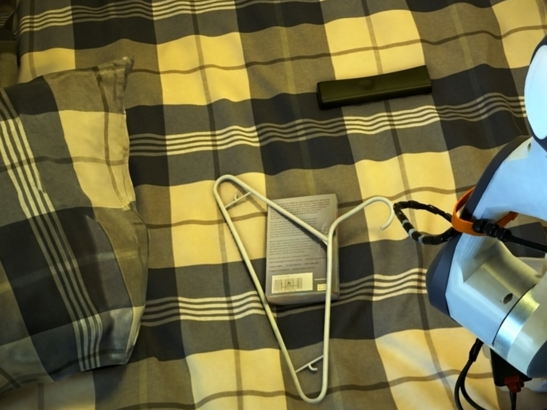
[request] Could you tell me how far apart pixel (410, 283) and the long black case @ (404, 82) really are? Measure in m. Round it.
[reply] 0.4 m.
[request] Depth reading at pixel (166, 52)? Measure in m. Round it.
[reply] 1.8 m.
[request] Given 2 m, is the white clothes hanger @ (324, 390) nearer the camera than that? (yes/no)
[reply] Yes.
[request] Now determine: pixel (16, 88) or the long black case @ (404, 82), which is farther from the camera?
[reply] The long black case @ (404, 82).
[request] What's the range from the camera to pixel (258, 159)? Measure in m. Round it.
[reply] 1.6 m.
[request] Depth of pixel (187, 152) from the viewer? Measure in m. Round it.
[reply] 1.6 m.
[request] Checking: how far is pixel (410, 283) from my camera right now? Measure in m. Round it.
[reply] 1.4 m.
[request] Work out how far pixel (298, 32) is from pixel (187, 152). Measure in m. Round it.
[reply] 0.3 m.
